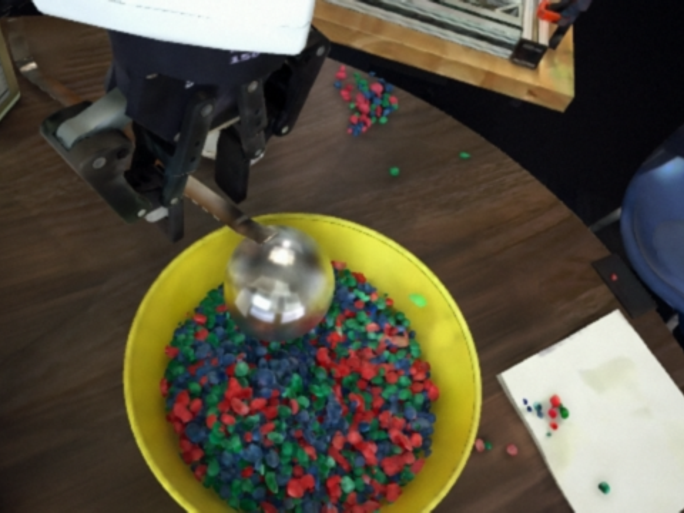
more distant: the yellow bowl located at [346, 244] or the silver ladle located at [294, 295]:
the yellow bowl
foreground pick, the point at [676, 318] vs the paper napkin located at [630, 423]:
the paper napkin located at [630, 423]
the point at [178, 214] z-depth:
30.3 centimetres
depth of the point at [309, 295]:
30.5 centimetres
